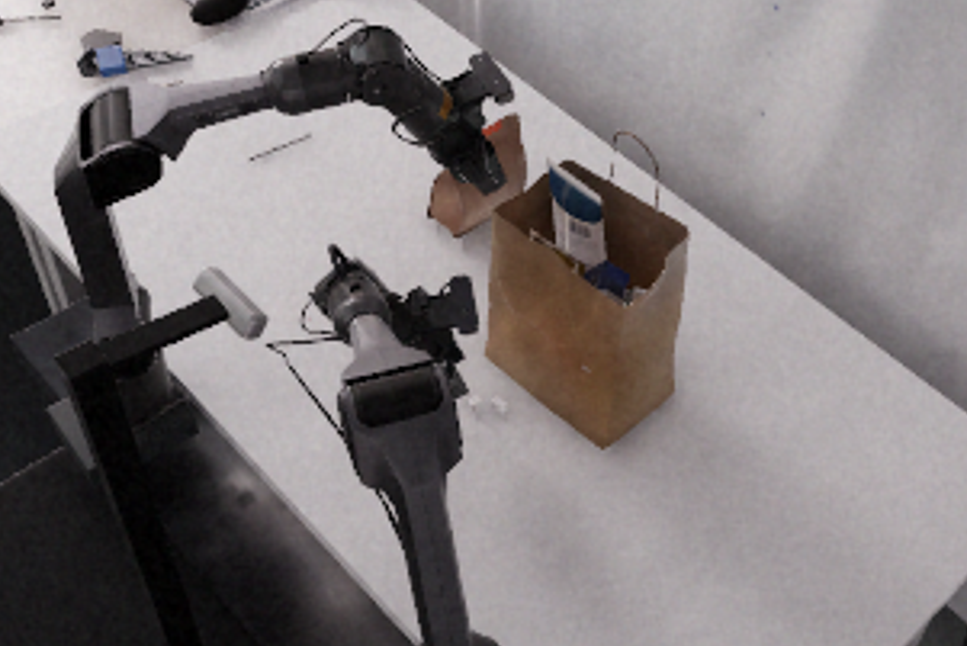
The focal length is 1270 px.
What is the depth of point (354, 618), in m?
1.387
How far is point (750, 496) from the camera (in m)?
1.517
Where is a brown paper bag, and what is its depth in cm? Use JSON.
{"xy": [567, 326], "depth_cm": 145.8}
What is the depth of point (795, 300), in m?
1.745
